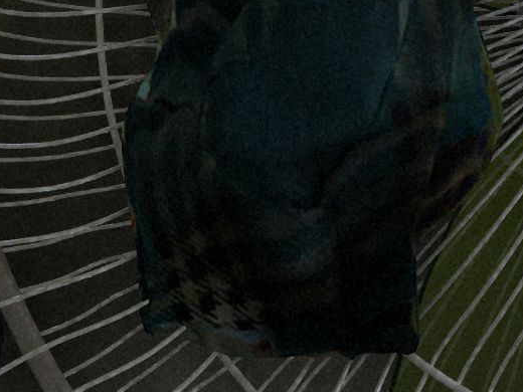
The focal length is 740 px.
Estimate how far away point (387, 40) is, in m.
0.171
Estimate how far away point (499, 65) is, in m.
0.256
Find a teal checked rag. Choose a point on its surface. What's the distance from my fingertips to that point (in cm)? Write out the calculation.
Where the fingertips would meet: pixel (324, 285), depth ≈ 10.8 cm
Teal checked rag: pixel (306, 83), depth ≈ 17.0 cm
Ahead = object depth - fingertip depth = 17.0 - 10.8 = 6.2 cm
Right of the fingertips ≈ -0.7 cm
Down from the fingertips ≈ -3.5 cm
Straight-line distance = √(ahead² + right² + down²) = √(6.2² + (-0.7)² + (-3.5)²) = 7.2 cm
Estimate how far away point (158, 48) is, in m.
0.188
